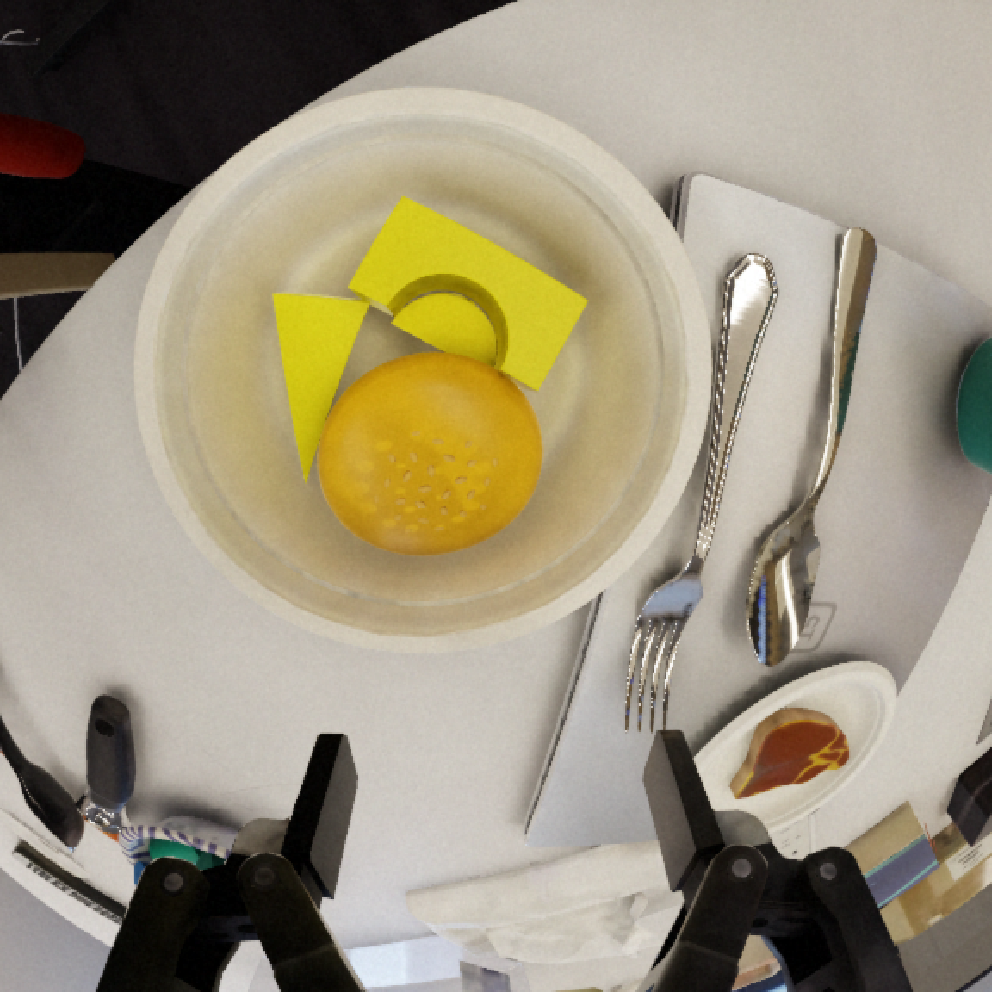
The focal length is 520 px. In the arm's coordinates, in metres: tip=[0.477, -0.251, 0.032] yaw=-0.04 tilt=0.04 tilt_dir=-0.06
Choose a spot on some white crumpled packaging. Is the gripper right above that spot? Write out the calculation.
White crumpled packaging: pixel (572, 942)
Where the gripper would land: (485, 567)
Offset right in the picture ≈ 0.068 m
Offset up in the picture ≈ -0.330 m
Picture right, in the arm's axes = (cos(yaw), sin(yaw)) = (cos(-0.04), sin(-0.04)) = (0.999, -0.040)
Picture up, in the arm's axes = (-sin(yaw), cos(yaw)) = (0.040, 0.999)
Move = offset right × picture right + offset up × picture up = 0.068 × (0.999, -0.040) + (-0.330) × (0.040, 0.999) = (0.055, -0.332) m
New position = tip + move = (0.477, -0.251) + (0.055, -0.332) = (0.532, -0.583) m
Distance to move = √(0.055² + (-0.332)²) = 0.337 m
Lined up (within 0.02 m)? 0.337 ≥ 0.02, so no
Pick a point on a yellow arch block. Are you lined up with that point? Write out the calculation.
Yellow arch block: pixel (431, 248)
Where the gripper would land: (485, 567)
Offset right in the picture ≈ -0.018 m
Offset up in the picture ≈ 0.119 m
Picture right, in the arm's axes = (cos(yaw), sin(yaw)) = (cos(-0.04), sin(-0.04)) = (0.999, -0.040)
Picture up, in the arm's axes = (-sin(yaw), cos(yaw)) = (0.040, 0.999)
Move = offset right × picture right + offset up × picture up = -0.018 × (0.999, -0.040) + 0.119 × (0.040, 0.999) = (-0.013, 0.120) m
New position = tip + move = (0.477, -0.251) + (-0.013, 0.120) = (0.464, -0.131) m
Distance to move = √((-0.013)² + 0.120²) = 0.121 m
Lined up (within 0.02 m)? 0.121 ≥ 0.02, so no
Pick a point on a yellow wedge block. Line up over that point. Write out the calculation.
Yellow wedge block: pixel (312, 364)
Where the gripper would land: (485, 567)
Offset right in the picture ≈ -0.053 m
Offset up in the picture ≈ 0.088 m
Picture right, in the arm's axes = (cos(yaw), sin(yaw)) = (cos(-0.04), sin(-0.04)) = (0.999, -0.040)
Picture up, in the arm's axes = (-sin(yaw), cos(yaw)) = (0.040, 0.999)
Move = offset right × picture right + offset up × picture up = -0.053 × (0.999, -0.040) + 0.088 × (0.040, 0.999) = (-0.049, 0.090) m
New position = tip + move = (0.477, -0.251) + (-0.049, 0.090) = (0.428, -0.161) m
Distance to move = √((-0.049)² + 0.090²) = 0.102 m
Already lined up (within 0.02 m)? 0.102 ≥ 0.02, so no
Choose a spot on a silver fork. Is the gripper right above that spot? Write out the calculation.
Silver fork: pixel (748, 316)
Where the gripper would land: (485, 567)
Offset right in the picture ≈ 0.087 m
Offset up in the picture ≈ 0.105 m
Picture right, in the arm's axes = (cos(yaw), sin(yaw)) = (cos(-0.04), sin(-0.04)) = (0.999, -0.040)
Picture up, in the arm's axes = (-sin(yaw), cos(yaw)) = (0.040, 0.999)
Move = offset right × picture right + offset up × picture up = 0.087 × (0.999, -0.040) + 0.105 × (0.040, 0.999) = (0.091, 0.101) m
New position = tip + move = (0.477, -0.251) + (0.091, 0.101) = (0.568, -0.150) m
Distance to move = √(0.091² + 0.101²) = 0.136 m
Lined up (within 0.02 m)? 0.136 ≥ 0.02, so no
